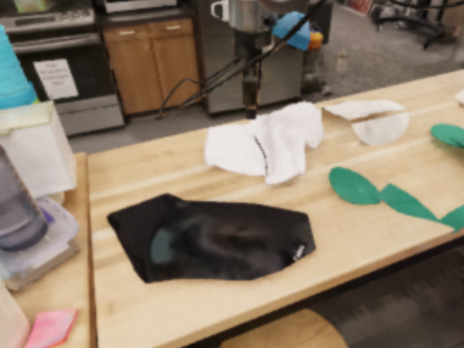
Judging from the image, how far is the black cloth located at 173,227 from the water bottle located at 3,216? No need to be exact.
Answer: ~28 centimeters
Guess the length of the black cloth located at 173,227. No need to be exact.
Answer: ~39 centimeters
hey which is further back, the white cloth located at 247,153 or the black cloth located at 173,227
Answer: The white cloth
